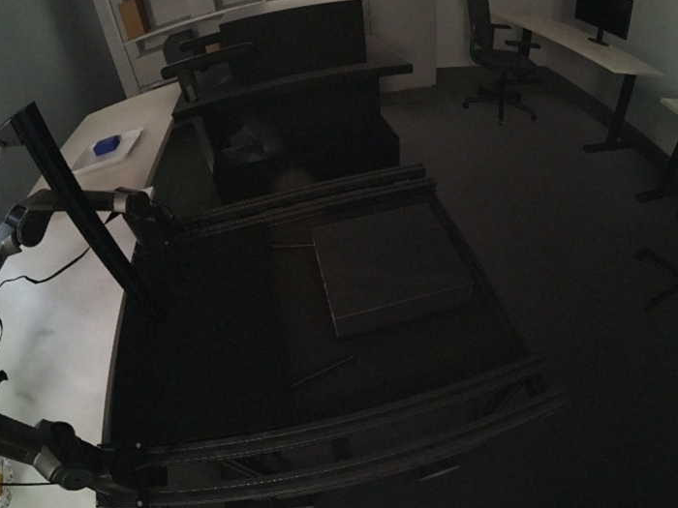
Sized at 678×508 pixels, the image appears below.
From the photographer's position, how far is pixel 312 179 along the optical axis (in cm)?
196.9

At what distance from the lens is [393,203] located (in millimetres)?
890

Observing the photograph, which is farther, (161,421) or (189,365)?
(189,365)

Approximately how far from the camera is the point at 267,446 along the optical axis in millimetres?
503

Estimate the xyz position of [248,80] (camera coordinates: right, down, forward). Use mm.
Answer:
(-423, -816, 1544)

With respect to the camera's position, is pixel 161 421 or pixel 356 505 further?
pixel 356 505

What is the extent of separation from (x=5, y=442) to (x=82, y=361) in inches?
15.80

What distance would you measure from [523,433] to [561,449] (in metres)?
0.169

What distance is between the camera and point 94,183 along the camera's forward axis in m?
1.171

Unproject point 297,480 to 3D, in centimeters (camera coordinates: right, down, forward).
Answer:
(-6.1, 33.7, 46.8)

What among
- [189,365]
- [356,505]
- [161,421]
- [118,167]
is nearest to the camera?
[161,421]

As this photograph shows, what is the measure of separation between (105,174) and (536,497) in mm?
1989

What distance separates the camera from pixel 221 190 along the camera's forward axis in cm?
187.6

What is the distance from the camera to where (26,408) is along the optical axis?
21.69 inches

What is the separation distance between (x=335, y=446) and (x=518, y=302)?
125.8 cm

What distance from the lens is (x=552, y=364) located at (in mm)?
1260

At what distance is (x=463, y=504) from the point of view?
3.166ft
